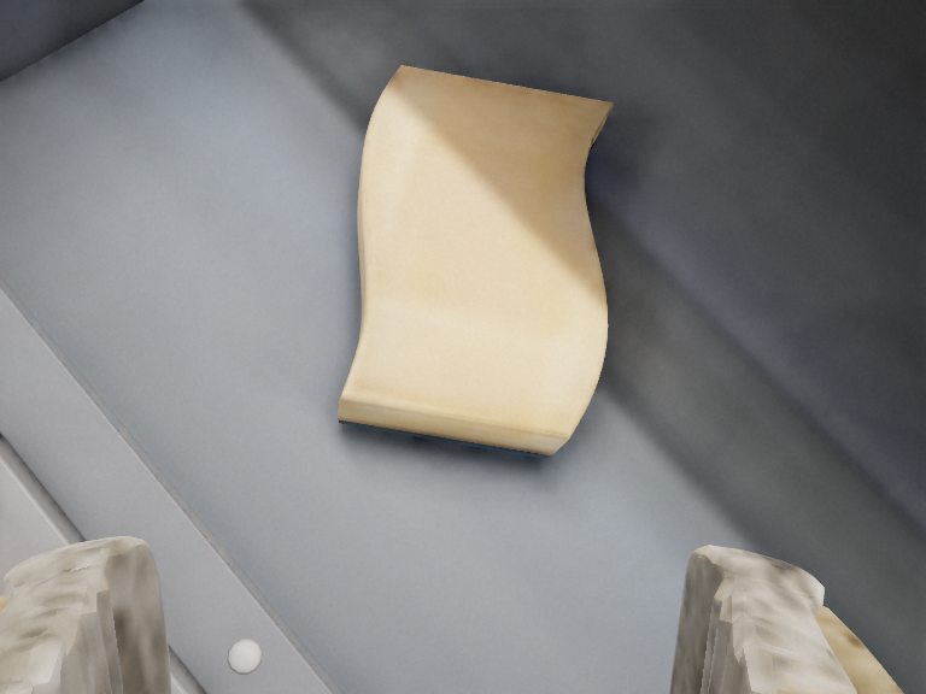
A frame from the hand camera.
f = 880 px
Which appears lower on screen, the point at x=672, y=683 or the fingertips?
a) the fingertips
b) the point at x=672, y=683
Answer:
b
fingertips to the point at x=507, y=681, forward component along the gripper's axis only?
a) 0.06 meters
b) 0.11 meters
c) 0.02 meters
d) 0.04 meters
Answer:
b
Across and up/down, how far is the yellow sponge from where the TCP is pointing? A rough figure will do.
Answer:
right: 0.01 meters; up: 0.02 meters
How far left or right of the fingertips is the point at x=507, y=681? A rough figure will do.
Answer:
right: 0.02 meters
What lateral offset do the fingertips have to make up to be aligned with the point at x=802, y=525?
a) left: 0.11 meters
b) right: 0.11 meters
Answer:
b
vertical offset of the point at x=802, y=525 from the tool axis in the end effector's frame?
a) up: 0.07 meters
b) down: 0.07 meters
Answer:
b
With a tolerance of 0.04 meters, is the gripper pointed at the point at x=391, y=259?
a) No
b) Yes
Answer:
b
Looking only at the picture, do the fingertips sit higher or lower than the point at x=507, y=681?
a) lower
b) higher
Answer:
b
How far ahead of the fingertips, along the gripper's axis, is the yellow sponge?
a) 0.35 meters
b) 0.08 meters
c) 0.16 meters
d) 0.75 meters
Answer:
c
